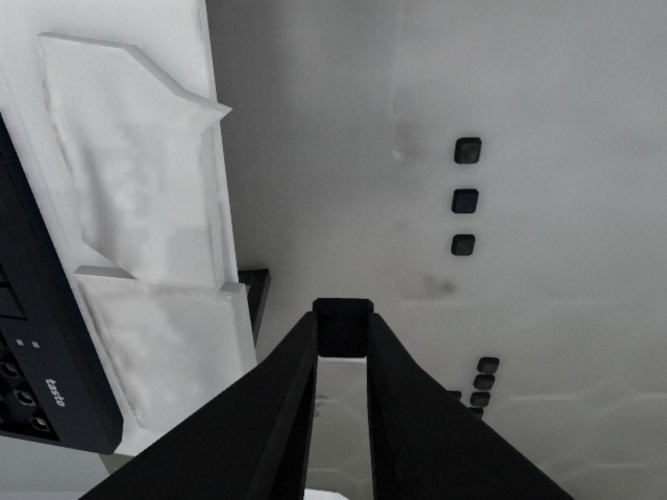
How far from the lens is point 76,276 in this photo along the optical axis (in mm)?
159

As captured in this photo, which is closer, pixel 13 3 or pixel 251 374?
pixel 251 374

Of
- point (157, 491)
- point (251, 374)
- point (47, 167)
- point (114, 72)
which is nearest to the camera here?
point (157, 491)

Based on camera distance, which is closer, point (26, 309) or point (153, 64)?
point (153, 64)

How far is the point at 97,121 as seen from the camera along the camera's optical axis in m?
0.12

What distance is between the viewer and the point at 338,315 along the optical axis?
109 millimetres

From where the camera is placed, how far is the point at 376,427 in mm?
95

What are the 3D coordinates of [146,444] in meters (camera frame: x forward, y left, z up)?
(0.221, 0.104, -0.108)

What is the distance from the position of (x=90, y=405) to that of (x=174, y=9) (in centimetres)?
17.5

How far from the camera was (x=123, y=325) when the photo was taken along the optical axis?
0.17 m

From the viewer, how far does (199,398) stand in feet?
0.60

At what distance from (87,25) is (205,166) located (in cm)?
5.1

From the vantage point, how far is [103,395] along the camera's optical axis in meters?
0.19

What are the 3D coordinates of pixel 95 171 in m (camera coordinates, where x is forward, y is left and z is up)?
(0.132, 0.079, 0.026)

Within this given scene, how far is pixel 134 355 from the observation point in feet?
0.57

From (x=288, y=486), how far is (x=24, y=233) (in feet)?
0.43
